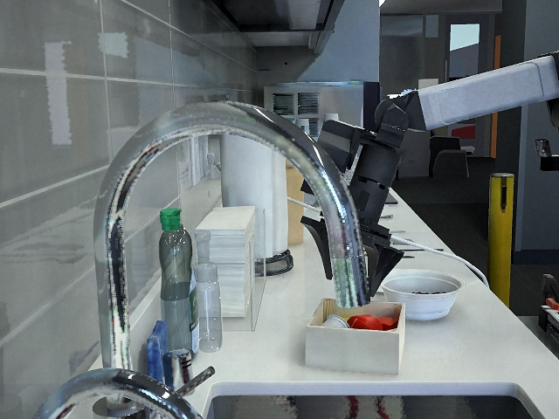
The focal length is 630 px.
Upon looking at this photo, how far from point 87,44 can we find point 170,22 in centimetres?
47.1

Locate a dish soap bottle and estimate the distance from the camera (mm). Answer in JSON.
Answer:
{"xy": [170, 254], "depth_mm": 890}

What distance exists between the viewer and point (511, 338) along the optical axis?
100.5 cm

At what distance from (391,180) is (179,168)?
0.455m

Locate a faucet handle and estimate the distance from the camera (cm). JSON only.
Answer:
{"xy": [204, 375], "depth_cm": 65.6}

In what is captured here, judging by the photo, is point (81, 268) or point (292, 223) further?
point (292, 223)

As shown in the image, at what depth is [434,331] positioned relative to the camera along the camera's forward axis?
1040 millimetres

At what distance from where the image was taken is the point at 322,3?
1.685 m

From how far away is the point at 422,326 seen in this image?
3.493 ft

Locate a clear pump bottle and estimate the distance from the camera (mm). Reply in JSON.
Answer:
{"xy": [213, 328], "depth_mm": 956}

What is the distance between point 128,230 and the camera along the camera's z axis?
836 mm

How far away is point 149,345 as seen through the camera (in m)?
0.807

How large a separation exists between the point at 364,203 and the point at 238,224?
1.130 ft

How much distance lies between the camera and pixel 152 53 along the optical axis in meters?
0.985

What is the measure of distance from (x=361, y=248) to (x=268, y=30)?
5.768 ft

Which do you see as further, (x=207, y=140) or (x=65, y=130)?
(x=207, y=140)

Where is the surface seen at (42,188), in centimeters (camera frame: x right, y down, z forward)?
(-20.9, -1.9, 55.9)

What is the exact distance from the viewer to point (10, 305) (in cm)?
49.6

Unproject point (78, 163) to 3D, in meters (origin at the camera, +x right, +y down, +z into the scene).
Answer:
(-0.207, -0.047, 0.650)

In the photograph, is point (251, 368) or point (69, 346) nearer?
point (69, 346)
